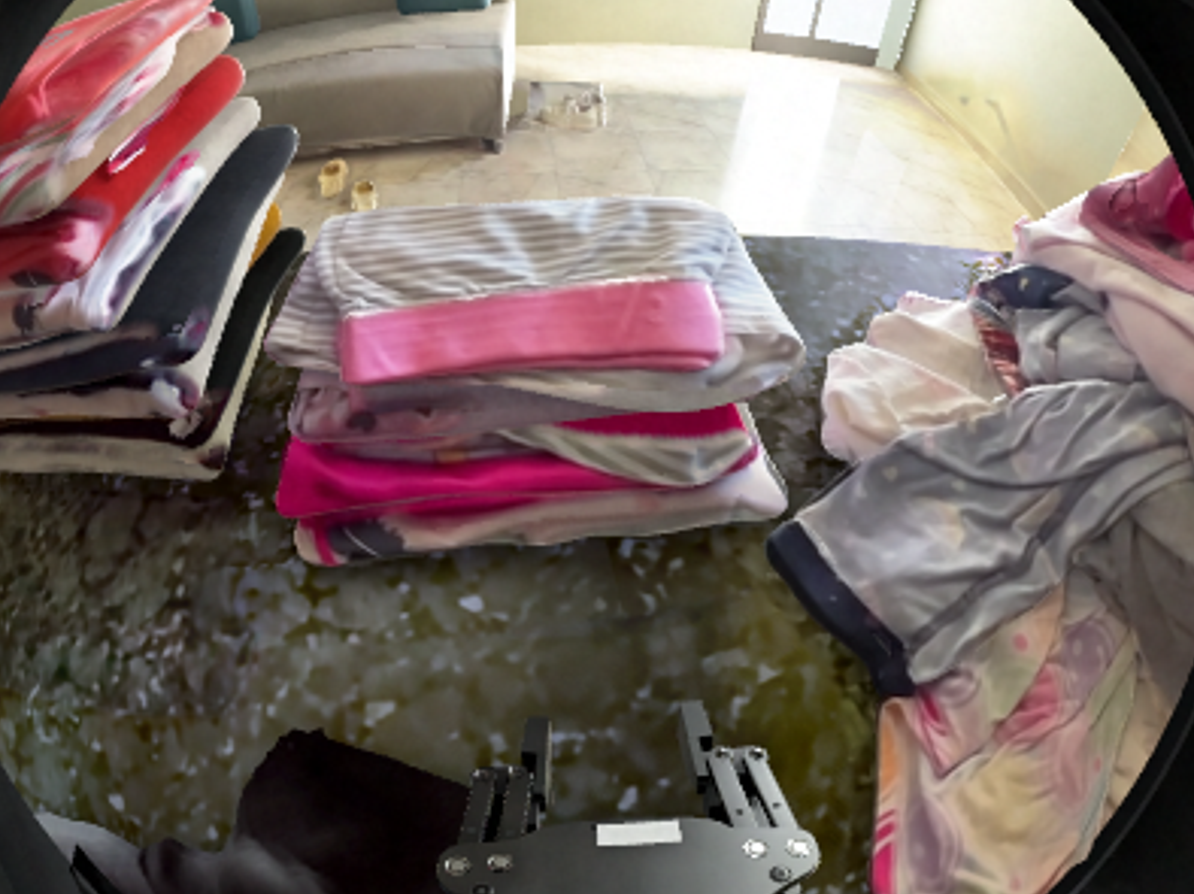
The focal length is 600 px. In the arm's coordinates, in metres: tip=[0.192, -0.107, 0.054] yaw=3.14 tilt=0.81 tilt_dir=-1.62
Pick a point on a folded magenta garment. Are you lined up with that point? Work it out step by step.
Folded magenta garment: at (692, 453)
Spot straight below the gripper: (605, 745)
Gap right in the picture: about 0.039 m
Gap up in the picture: about 0.112 m
Picture right, in the arm's axes = (cos(yaw), sin(yaw)) = (cos(3.14), sin(3.14)) = (-1.000, 0.002)
Picture up, in the arm's axes = (-sin(yaw), cos(yaw)) = (-0.002, -1.000)
Move = gap right * picture right + gap up * picture up = 0.039 * (-1.000, 0.002) + 0.112 * (-0.002, -1.000) = (-0.039, -0.112) m
Target = tip + move = (0.192, -0.107) + (-0.039, -0.112) = (0.153, -0.219) m
Length of the move = sqrt((-0.039)^2 + (-0.112)^2) = 0.119 m
Lined up (within 0.02 m)? 0.119 >= 0.02, so no
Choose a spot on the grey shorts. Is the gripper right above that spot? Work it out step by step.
Grey shorts: at (925, 592)
Spot straight below the gripper: (605, 745)
Gap right in the picture: about 0.144 m
Gap up in the picture: about 0.046 m
Picture right, in the arm's axes = (cos(yaw), sin(yaw)) = (cos(3.14), sin(3.14)) = (-1.000, 0.002)
Picture up, in the arm's axes = (-sin(yaw), cos(yaw)) = (-0.002, -1.000)
Move = gap right * picture right + gap up * picture up = 0.144 * (-1.000, 0.002) + 0.046 * (-0.002, -1.000) = (-0.144, -0.046) m
Target = tip + move = (0.192, -0.107) + (-0.144, -0.046) = (0.048, -0.153) m
Length of the move = sqrt((-0.144)^2 + (-0.046)^2) = 0.151 m
Lined up (within 0.02 m)? 0.151 >= 0.02, so no
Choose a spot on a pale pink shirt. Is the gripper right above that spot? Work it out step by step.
Pale pink shirt: at (928, 356)
Spot straight below the gripper: (605, 745)
Gap right in the picture: about 0.194 m
Gap up in the picture: about 0.182 m
Picture right, in the arm's axes = (cos(yaw), sin(yaw)) = (cos(3.14), sin(3.14)) = (-1.000, 0.002)
Picture up, in the arm's axes = (-sin(yaw), cos(yaw)) = (-0.002, -1.000)
Move = gap right * picture right + gap up * picture up = 0.194 * (-1.000, 0.002) + 0.182 * (-0.002, -1.000) = (-0.194, -0.182) m
Target = tip + move = (0.192, -0.107) + (-0.194, -0.182) = (-0.002, -0.289) m
Length of the move = sqrt((-0.194)^2 + (-0.182)^2) = 0.266 m
Lined up (within 0.02 m)? 0.266 >= 0.02, so no
